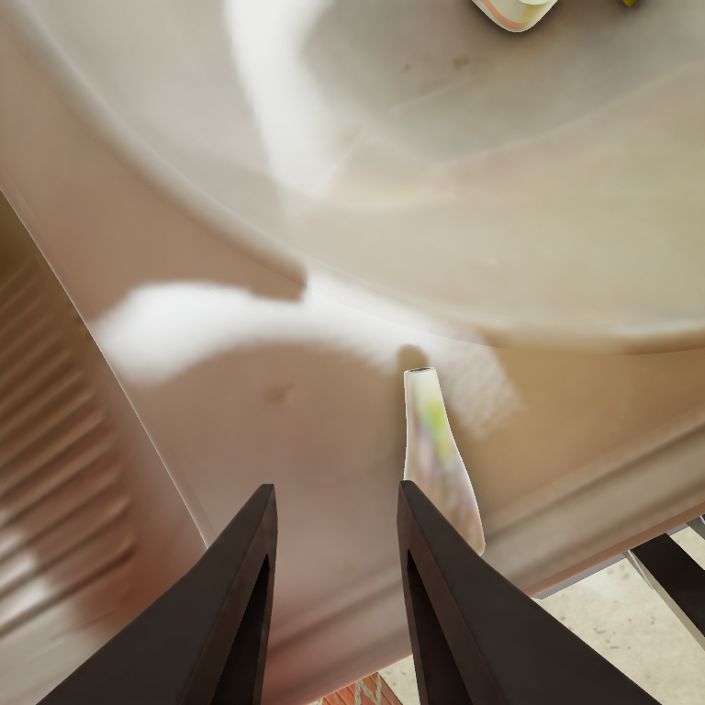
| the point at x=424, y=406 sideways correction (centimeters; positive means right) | +3.2 |
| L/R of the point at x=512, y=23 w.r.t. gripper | right |
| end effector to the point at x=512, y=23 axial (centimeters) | 32.7 |
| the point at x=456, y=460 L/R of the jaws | right |
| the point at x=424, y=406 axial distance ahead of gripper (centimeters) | 5.7 |
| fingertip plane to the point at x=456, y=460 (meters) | 0.048 |
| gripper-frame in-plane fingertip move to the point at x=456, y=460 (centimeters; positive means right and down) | (+4.4, +3.0) |
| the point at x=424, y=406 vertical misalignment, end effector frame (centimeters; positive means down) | +1.2 |
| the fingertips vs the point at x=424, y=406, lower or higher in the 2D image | lower |
